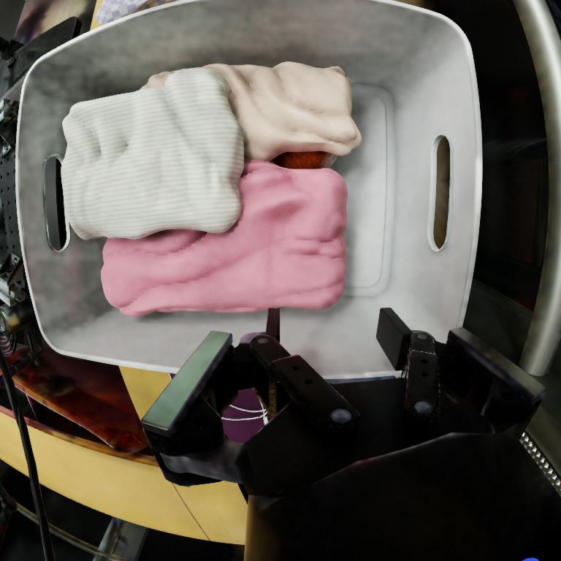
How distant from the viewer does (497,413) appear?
0.070 m

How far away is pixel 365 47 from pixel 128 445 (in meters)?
0.779

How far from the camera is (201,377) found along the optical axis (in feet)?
0.287

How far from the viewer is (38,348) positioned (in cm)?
39.5

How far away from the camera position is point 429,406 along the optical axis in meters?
0.069

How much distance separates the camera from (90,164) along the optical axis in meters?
0.195

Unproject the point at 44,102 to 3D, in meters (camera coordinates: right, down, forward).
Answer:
(-0.234, -0.176, 0.163)

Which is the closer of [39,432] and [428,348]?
[428,348]

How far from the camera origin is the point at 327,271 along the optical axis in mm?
244

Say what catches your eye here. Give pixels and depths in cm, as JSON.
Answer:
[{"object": "peach cloth", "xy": [271, 110], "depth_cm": 20.9}, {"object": "pink cloth", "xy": [299, 222], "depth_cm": 23.5}]

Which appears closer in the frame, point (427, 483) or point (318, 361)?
point (427, 483)

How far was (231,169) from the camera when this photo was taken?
21.3 cm

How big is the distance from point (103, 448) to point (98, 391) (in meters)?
0.153

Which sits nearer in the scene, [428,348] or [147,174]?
[428,348]

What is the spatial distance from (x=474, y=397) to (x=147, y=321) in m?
0.294

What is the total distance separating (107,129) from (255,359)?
0.228 m

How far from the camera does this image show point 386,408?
79 mm

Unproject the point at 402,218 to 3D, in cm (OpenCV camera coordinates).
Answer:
(13.8, -7.0, 29.1)
